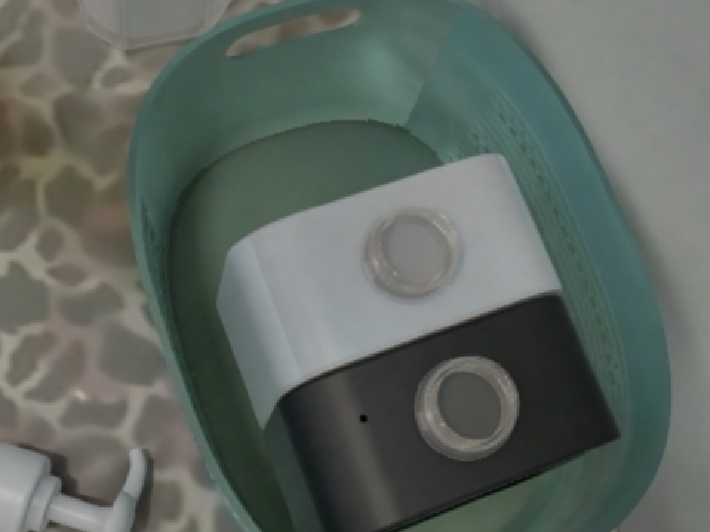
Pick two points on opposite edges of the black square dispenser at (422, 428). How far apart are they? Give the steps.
True size ≈ 11.2 cm
Edge pixels: (280, 485), (591, 361)
Size in the image = √((591 - 280)² + (485 - 361)²) = 335 px
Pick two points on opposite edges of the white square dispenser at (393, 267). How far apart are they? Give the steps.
True size ≈ 11.4 cm
Edge pixels: (229, 342), (527, 207)
Size in the image = √((527 - 229)² + (342 - 207)²) = 327 px
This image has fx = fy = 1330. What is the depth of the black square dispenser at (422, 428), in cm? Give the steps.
Depth = focal length × true size / size in the image = 1330 × 11.2 / 335 = 44.5 cm
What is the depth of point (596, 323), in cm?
48.1
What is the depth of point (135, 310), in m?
0.510
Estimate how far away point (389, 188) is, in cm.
42.7
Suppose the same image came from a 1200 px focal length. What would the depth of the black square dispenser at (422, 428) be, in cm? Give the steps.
Depth = focal length × true size / size in the image = 1200 × 11.2 / 335 = 40.1 cm
